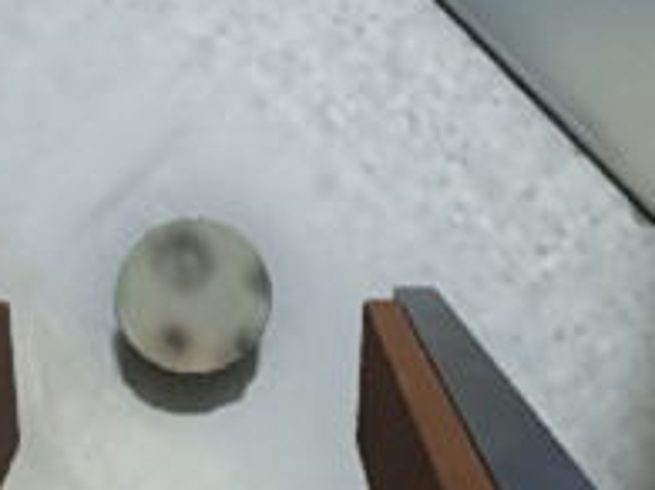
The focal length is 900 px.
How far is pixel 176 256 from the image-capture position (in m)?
0.111

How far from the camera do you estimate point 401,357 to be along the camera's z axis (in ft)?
0.229

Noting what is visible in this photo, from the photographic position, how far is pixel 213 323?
0.369 feet

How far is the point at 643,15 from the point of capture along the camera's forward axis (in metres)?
0.126

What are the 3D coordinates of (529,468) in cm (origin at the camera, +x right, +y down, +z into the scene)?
(1.2, 1.3, 5.4)

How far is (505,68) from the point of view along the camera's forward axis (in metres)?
0.125

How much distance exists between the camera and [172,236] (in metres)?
0.111

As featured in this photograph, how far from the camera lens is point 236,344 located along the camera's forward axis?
0.370 ft

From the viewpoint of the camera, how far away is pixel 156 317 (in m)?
0.111

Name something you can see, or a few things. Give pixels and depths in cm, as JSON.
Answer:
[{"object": "small disc", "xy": [199, 290], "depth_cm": 11.2}]

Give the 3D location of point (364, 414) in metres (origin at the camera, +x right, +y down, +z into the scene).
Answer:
(0.003, 0.015, 0.081)
